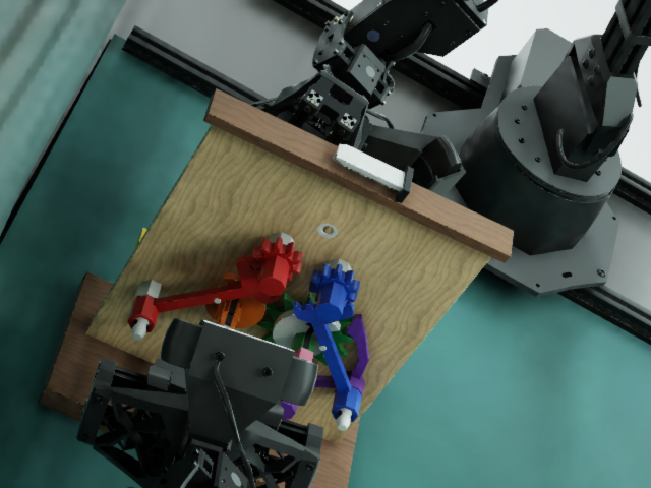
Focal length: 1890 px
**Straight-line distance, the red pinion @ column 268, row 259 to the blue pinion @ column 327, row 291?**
0.05 metres

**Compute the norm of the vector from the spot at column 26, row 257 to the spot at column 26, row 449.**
0.17 metres

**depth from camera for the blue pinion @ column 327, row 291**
1.27 metres

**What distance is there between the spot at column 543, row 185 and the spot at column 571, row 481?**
0.25 metres

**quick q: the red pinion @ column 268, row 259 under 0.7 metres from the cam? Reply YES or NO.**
NO

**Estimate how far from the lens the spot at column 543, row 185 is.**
1.59 metres

